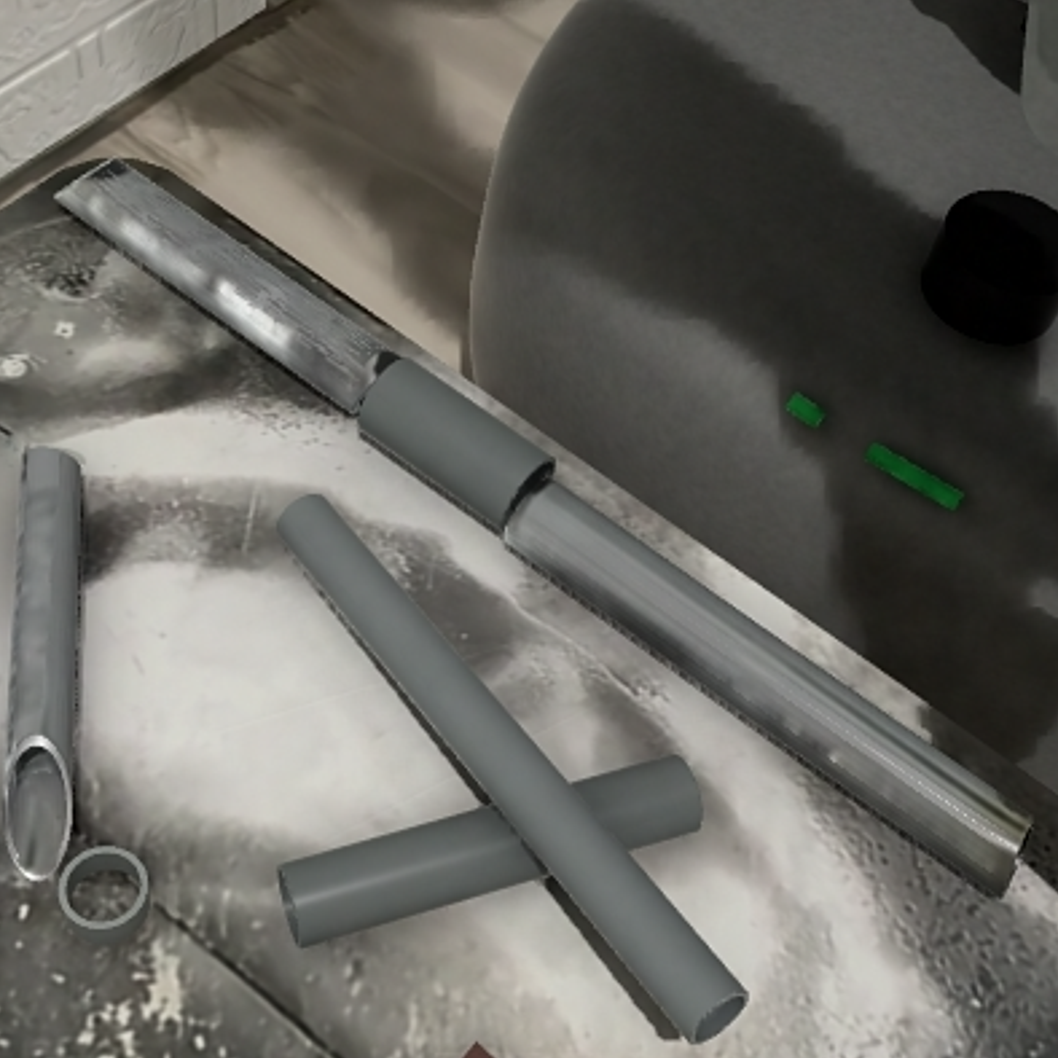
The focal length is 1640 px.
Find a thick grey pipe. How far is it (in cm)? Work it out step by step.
Pixel: (954, 801)
Edge pixels: (518, 507), (1020, 859)
Size in pixels = √((1020 − 518)² + (859 − 507)²) = 613 px
Physical size ≈ 20.4 cm
Depth = focal length × physical size / size in pixels = 1640 × 20.4 / 613 = 54.6 cm
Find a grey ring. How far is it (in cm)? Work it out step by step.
Pixel: (76, 868)
Edge pixels: (104, 846), (104, 944)
Size in pixels = 944 − 846 = 98 px
Physical size ≈ 2.9 cm
Depth = focal length × physical size / size in pixels = 1640 × 2.9 / 98 = 48.5 cm
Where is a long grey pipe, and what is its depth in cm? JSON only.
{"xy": [326, 549], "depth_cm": 55.9}
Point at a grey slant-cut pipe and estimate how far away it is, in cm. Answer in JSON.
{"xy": [33, 806], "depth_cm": 51.9}
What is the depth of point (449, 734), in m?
0.514
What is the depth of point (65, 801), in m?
0.516
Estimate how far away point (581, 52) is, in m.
0.780
